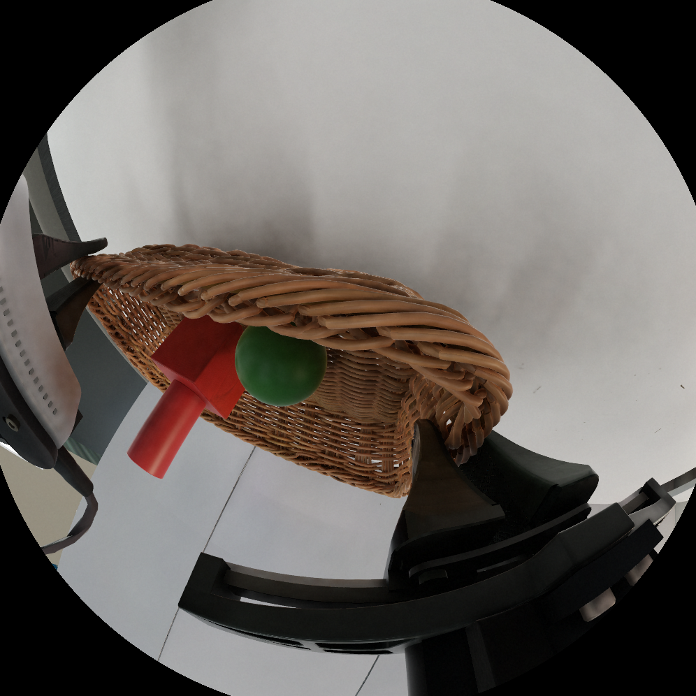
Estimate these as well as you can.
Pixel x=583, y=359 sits 135 mm from the camera.
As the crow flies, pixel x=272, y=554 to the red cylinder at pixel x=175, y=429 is 428 mm.
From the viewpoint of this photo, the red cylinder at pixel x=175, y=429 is 124 mm away.
